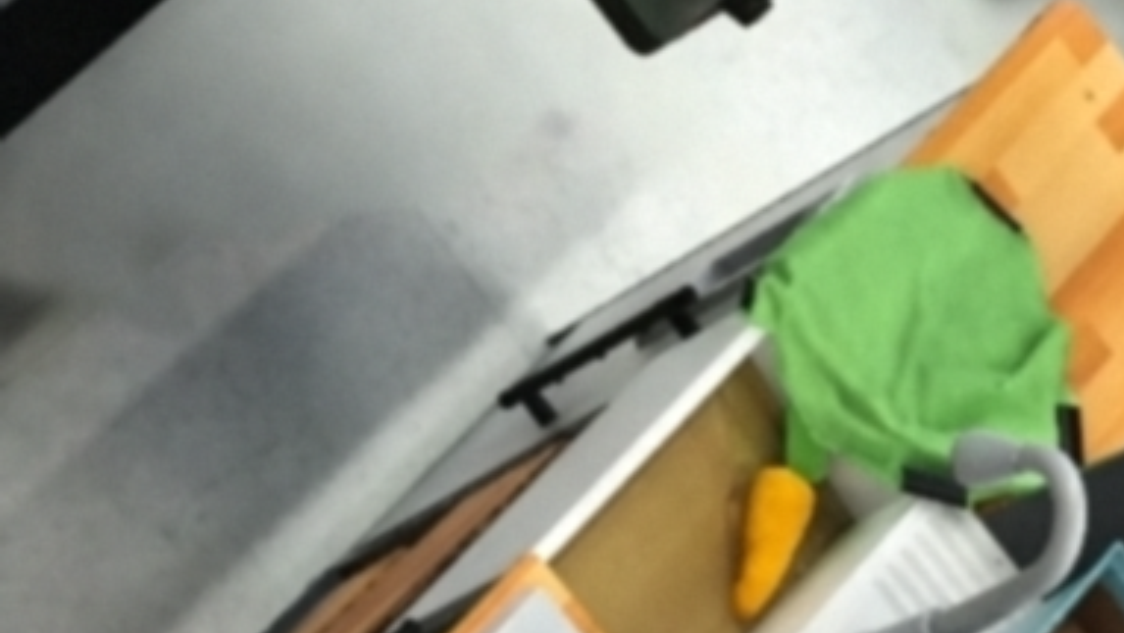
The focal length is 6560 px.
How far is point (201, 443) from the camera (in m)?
4.65
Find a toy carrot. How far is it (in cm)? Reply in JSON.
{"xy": [807, 463], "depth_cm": 431.9}
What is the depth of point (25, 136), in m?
4.64
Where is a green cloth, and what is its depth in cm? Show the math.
Pixel: (898, 363)
Edges: (837, 200), (1017, 494)
Span in pixels = √((1017 − 837)² + (494 − 200)²) = 345 px
Real span ≈ 23.1 cm
Depth = focal length × real span / span in pixels = 6560 × 23.1 / 345 = 439.2 cm
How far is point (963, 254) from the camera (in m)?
4.38
